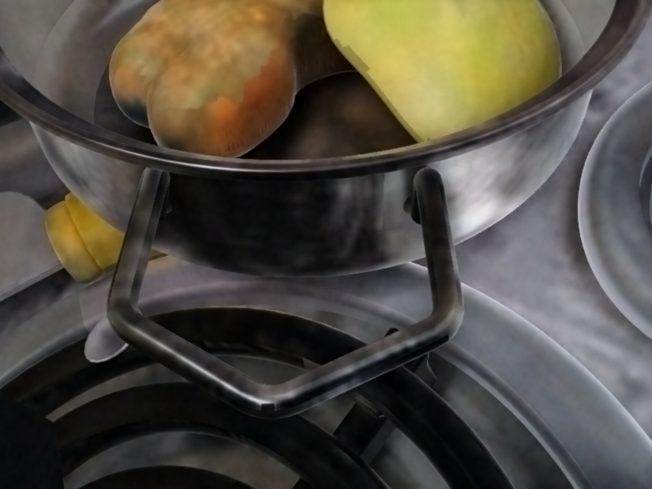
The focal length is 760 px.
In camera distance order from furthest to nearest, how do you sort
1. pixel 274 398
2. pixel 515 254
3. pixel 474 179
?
pixel 515 254 > pixel 474 179 > pixel 274 398

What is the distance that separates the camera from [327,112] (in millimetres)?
125

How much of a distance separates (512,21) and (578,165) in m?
0.027

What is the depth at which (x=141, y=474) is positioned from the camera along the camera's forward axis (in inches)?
3.94

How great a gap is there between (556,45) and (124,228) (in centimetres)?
7.0

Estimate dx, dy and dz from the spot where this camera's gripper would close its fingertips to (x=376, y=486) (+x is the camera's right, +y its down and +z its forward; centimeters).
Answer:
(0.2, 0.5, 0.8)

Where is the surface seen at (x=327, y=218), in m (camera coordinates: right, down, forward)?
(0.000, -0.003, 0.090)

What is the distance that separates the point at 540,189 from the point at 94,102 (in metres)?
0.076

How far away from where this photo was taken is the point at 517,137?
91 mm

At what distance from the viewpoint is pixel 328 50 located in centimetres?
12.3

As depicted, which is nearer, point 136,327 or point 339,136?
point 136,327

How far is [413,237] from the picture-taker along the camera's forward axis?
96 millimetres

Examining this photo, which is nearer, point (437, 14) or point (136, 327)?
point (136, 327)

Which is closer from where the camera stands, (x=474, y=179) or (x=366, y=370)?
(x=366, y=370)

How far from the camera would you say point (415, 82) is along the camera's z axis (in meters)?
0.106

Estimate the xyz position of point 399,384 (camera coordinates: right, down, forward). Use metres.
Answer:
(0.009, 0.017, 0.095)

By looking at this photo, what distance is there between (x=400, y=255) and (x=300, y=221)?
15 millimetres

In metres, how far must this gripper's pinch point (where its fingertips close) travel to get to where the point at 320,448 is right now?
0.012

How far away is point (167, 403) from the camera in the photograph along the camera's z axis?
104 millimetres

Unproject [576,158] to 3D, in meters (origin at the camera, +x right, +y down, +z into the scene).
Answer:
(0.040, -0.014, 0.123)

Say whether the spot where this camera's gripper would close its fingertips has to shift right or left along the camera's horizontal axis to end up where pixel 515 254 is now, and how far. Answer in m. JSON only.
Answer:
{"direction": "right", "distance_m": 0.026}

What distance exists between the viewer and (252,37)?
110mm

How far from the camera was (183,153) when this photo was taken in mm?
83

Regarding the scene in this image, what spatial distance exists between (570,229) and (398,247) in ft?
0.118

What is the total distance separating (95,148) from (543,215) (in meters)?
0.071

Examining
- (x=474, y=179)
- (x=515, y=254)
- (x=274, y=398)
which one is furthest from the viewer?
(x=515, y=254)

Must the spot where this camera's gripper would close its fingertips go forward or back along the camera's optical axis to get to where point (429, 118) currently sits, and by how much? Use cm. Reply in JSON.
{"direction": "forward", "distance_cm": 2.3}
